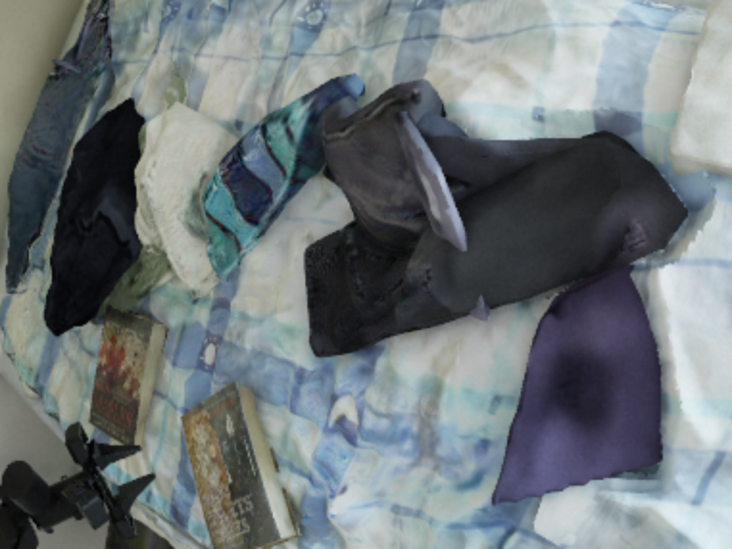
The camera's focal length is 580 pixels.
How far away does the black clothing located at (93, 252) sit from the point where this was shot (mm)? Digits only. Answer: 1036
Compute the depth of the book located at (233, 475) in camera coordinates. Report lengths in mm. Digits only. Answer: 824
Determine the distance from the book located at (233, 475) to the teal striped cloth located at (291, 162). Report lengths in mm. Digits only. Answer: 461
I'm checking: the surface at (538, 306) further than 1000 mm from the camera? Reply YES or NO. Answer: NO.
